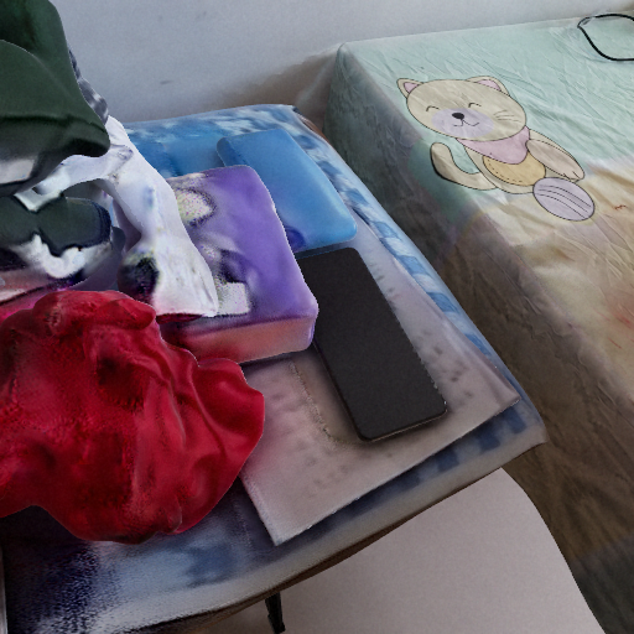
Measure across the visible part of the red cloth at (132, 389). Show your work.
True span ≈ 12.2 cm
Opposite edges: (132, 298), (132, 544)
Apparent span = 544 − 298 = 246 px
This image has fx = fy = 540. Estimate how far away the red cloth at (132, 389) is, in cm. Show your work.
Depth = focal length × true span / apparent span = 540 × 12.2 / 246 = 26.8 cm
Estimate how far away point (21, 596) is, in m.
0.271
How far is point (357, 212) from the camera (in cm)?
47.3
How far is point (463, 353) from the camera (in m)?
0.390
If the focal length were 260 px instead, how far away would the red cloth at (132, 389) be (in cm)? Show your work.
Depth = focal length × true span / apparent span = 260 × 12.2 / 246 = 12.9 cm
